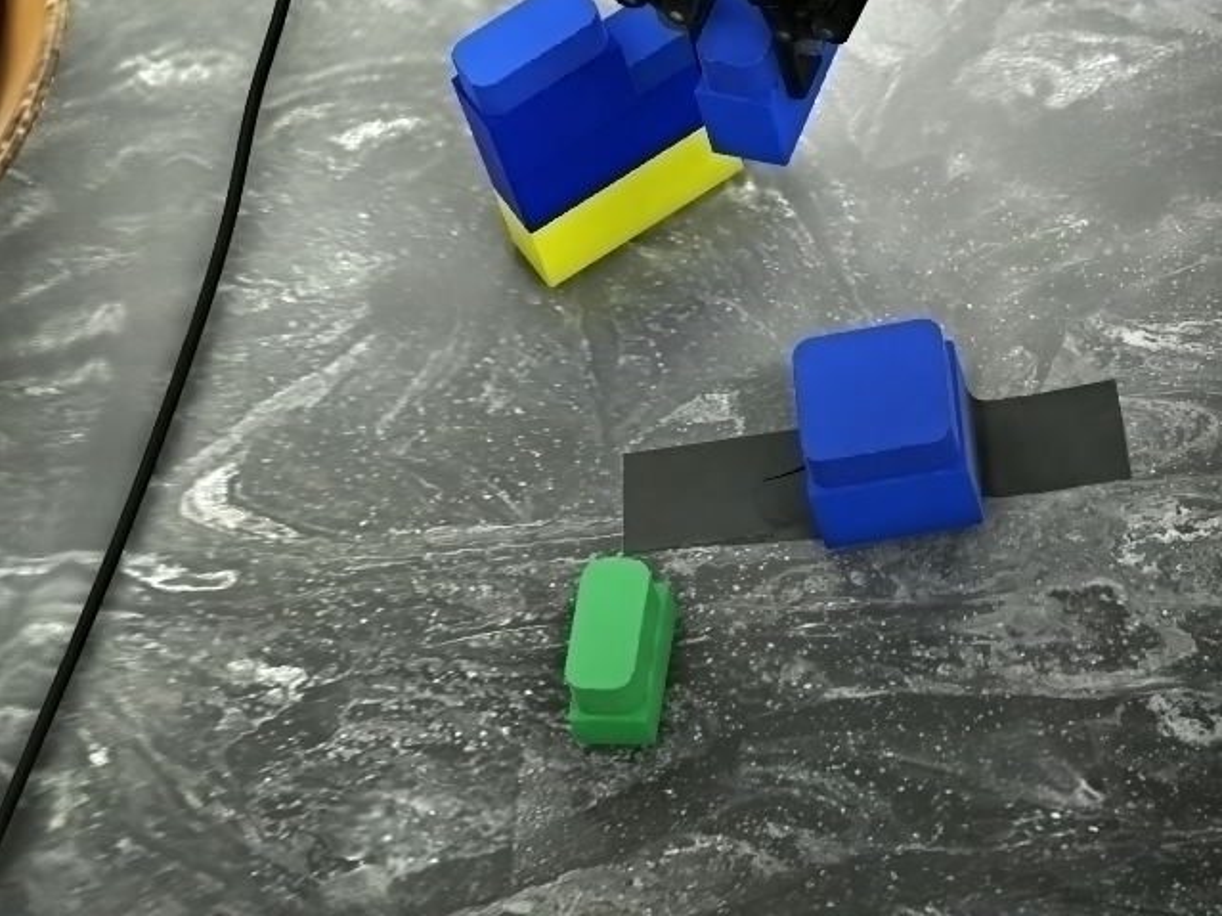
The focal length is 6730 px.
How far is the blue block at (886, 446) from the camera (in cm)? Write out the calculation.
True size ≈ 8.4 cm
Endpoints: (867, 327), (902, 536)
Size in the image = √((902 - 867)² + (536 - 327)²) = 212 px
Depth = focal length · true size / size in the image = 6730 · 8.4 / 212 = 266.7 cm
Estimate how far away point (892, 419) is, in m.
2.610
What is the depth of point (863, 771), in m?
2.590
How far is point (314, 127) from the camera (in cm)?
284.6
